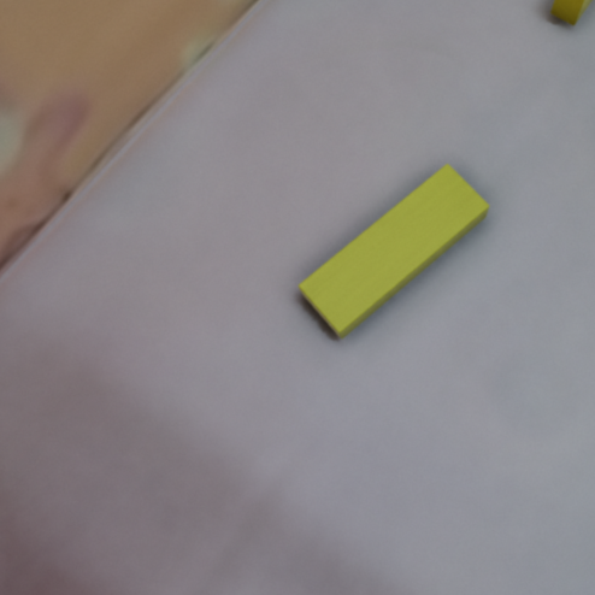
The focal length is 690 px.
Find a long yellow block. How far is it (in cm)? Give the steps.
Location: (416, 243)
Endpoints: (319, 313), (469, 185)
Apparent size = √((469 − 319)² + (313 − 185)²) = 197 px
True size ≈ 8.9 cm
Depth = focal length × true size ÷ apparent size = 690 × 8.9 ÷ 197 = 31.2 cm
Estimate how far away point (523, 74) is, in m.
0.35
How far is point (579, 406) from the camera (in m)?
0.30
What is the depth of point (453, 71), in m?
0.35
